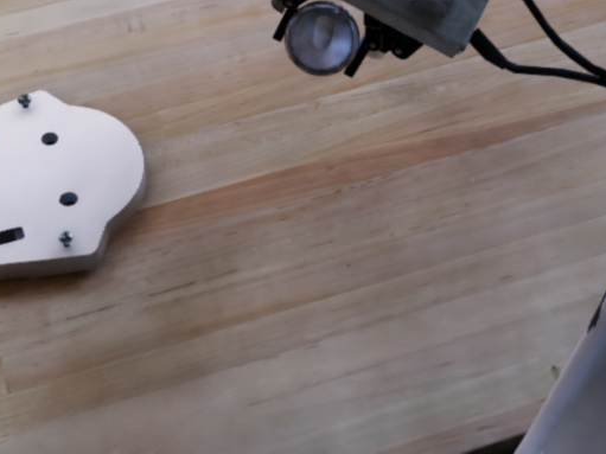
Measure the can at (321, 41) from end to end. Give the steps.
True size ≈ 5.2 cm
Opposite edges: (321, 0), (321, 75)
Apparent size = 75 - 0 = 75 px
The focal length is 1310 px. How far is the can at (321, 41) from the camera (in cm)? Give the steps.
Distance from the camera = focal length * true size / apparent size = 1310 * 5.2 / 75 = 90.8 cm
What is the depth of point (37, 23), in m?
1.232
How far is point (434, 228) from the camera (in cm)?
106.7
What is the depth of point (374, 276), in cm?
103.8
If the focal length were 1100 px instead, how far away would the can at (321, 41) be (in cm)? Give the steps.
Distance from the camera = focal length * true size / apparent size = 1100 * 5.2 / 75 = 76.3 cm
